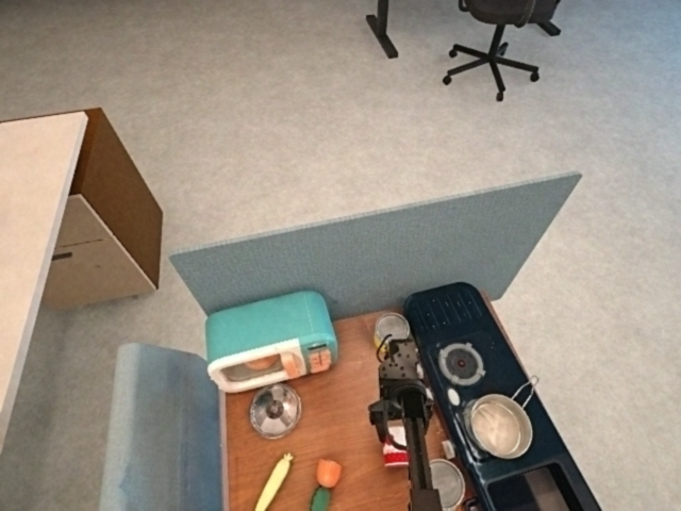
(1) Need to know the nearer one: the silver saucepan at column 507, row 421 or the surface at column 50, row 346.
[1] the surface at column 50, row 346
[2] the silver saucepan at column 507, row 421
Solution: [2]
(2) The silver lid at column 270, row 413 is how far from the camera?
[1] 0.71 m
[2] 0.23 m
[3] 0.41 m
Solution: [1]
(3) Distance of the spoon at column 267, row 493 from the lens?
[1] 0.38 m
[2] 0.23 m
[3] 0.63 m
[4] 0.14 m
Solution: [3]
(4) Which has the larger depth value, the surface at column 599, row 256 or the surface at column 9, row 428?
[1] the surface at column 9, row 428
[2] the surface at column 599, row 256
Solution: [2]
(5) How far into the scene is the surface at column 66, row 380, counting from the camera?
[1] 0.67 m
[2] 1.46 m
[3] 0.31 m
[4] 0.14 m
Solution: [2]
